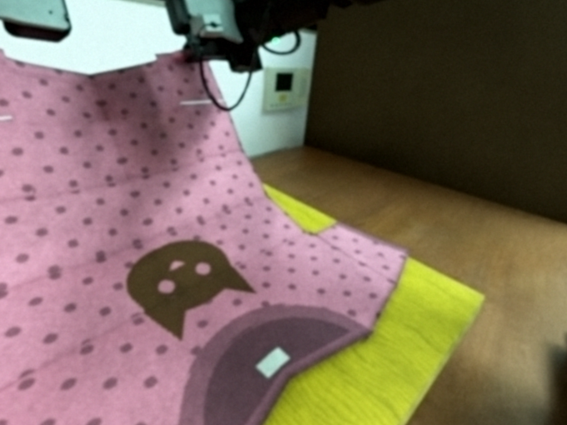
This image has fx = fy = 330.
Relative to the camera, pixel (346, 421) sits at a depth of 24.2 cm.
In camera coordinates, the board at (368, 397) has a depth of 25.7 cm.
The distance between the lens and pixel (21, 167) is 30.4 cm.
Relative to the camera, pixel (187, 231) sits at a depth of 38.1 cm.
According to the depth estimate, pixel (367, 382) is 26.7 cm from the camera.
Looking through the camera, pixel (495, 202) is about 82.7 cm away.
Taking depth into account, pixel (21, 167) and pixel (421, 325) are 39.4 cm apart.
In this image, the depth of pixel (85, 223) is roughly 32.7 cm.
